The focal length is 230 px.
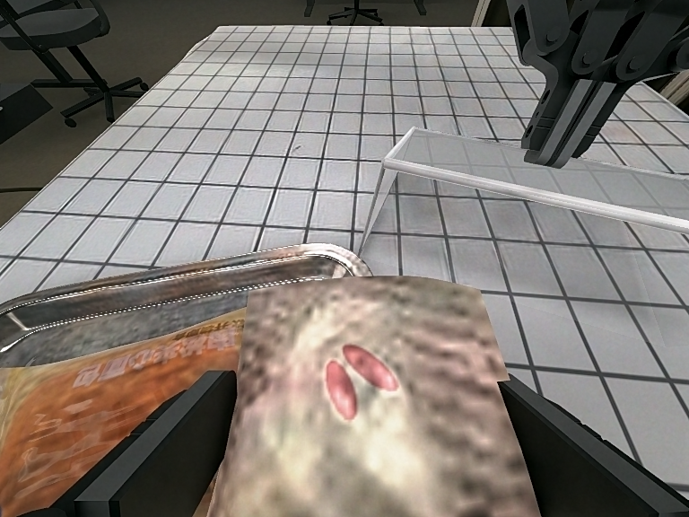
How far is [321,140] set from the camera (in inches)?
10.49

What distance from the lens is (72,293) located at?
15.1 centimetres

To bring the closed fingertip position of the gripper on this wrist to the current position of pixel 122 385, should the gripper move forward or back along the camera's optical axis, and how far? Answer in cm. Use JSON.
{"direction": "forward", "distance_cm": 3.6}

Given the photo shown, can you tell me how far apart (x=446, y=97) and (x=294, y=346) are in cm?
37.3

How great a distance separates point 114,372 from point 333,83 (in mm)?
396

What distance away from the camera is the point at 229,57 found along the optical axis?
0.395 m

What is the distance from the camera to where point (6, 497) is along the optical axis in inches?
3.57

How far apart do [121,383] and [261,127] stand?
0.275m

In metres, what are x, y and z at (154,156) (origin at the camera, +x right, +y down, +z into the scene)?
(-0.207, -0.111, 0.255)

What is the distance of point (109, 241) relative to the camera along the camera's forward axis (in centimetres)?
19.5

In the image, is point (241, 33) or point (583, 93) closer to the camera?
point (583, 93)

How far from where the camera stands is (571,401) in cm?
13.2

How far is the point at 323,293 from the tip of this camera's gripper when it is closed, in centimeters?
3.6

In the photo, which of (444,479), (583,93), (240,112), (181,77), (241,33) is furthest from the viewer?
(241,33)

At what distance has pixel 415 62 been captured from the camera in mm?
374

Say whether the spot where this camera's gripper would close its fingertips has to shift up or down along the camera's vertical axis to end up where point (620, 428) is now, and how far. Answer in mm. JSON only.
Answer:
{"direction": "down", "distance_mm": 48}

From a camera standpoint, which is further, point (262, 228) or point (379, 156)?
point (379, 156)

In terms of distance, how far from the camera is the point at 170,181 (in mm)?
234

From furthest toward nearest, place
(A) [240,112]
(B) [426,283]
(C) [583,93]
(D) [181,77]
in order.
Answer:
(D) [181,77] > (A) [240,112] > (C) [583,93] > (B) [426,283]

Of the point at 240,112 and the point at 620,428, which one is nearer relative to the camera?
the point at 620,428

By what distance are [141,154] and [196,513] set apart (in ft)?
1.039

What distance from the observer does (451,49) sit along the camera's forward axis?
1.306ft

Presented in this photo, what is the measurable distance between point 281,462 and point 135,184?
288 mm

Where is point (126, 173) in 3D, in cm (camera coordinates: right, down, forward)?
(-22.4, -8.7, 24.1)

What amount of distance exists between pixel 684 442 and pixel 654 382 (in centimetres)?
2.7

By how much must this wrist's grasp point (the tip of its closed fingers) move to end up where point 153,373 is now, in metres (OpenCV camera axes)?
(-0.096, 0.013, 0.039)

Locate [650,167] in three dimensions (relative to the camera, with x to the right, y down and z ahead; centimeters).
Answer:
(30.5, -9.1, 23.4)
